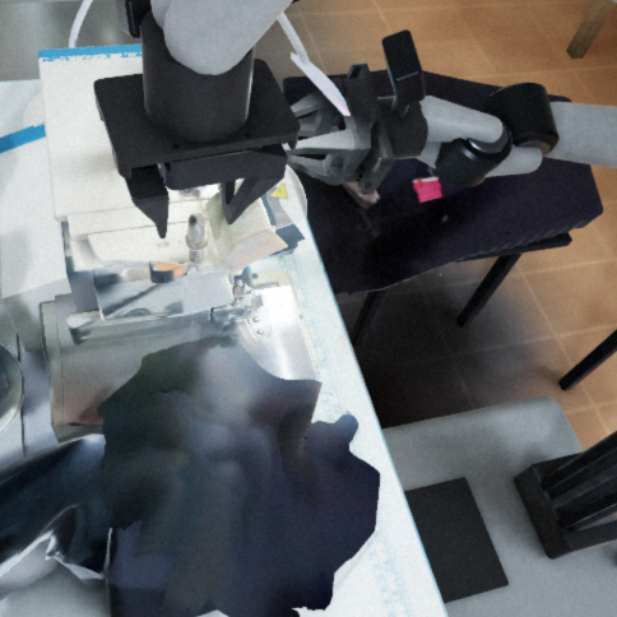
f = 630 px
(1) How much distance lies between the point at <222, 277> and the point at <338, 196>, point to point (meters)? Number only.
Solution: 0.678
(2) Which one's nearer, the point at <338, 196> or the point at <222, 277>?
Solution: point at <222, 277>
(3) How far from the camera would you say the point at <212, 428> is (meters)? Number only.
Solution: 0.484
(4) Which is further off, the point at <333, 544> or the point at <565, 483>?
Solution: point at <565, 483>
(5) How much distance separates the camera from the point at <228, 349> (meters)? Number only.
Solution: 0.539
